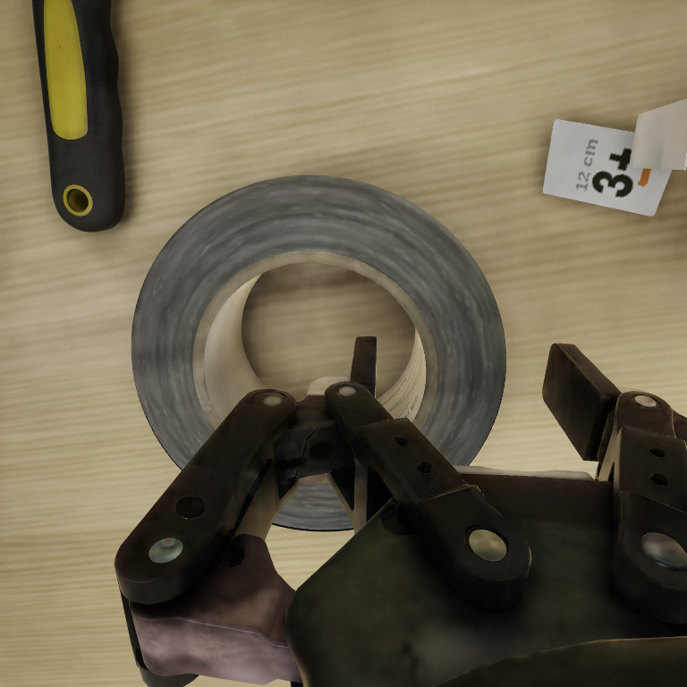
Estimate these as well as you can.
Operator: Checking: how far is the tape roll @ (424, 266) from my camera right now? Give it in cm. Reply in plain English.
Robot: About 14.2 centimetres.
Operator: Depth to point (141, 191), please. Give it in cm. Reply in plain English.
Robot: I'd estimate 18.8 centimetres.
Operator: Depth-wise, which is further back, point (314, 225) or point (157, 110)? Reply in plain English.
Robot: Point (157, 110), it's more distant.
